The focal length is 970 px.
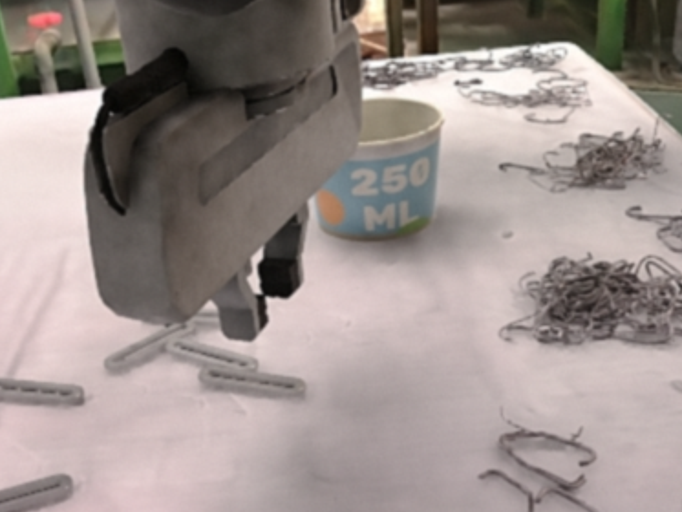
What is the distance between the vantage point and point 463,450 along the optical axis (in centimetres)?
43.5

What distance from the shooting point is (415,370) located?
1.632ft

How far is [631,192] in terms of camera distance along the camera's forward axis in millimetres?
681

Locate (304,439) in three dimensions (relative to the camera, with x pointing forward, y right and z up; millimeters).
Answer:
(450, -17, -86)

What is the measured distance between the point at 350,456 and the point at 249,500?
52mm

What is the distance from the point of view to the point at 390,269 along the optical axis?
1.976ft

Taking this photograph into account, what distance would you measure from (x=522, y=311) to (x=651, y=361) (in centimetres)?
7.9

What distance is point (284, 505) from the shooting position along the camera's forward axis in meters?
0.408

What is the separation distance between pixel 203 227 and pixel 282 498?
0.126m

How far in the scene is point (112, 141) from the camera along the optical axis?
0.332m

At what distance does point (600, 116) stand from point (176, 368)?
46.9cm

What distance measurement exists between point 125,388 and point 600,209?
34.1cm

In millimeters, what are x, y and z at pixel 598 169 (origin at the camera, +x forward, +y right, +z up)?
(719, 184, 61)

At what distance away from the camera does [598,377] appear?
481 millimetres

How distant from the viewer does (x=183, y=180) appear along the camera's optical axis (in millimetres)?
351

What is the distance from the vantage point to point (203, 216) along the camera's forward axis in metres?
0.368

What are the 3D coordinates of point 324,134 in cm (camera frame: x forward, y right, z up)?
(47.1, -0.8, 5.8)

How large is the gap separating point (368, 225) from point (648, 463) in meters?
0.265
